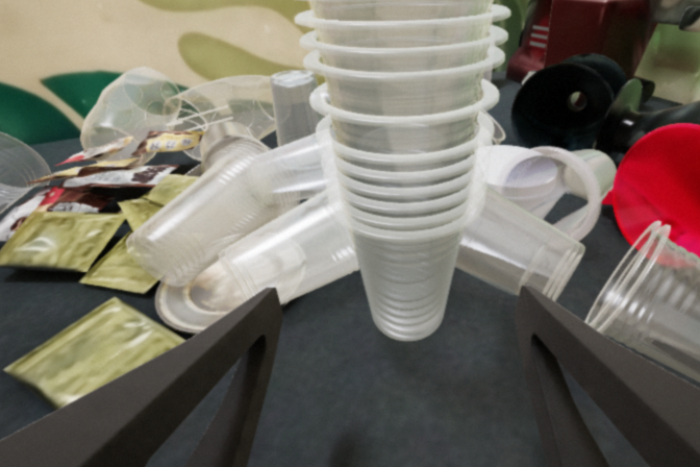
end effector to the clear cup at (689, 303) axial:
0.9 inches
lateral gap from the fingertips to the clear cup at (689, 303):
4.7 inches to the right
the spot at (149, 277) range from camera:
8.8 inches
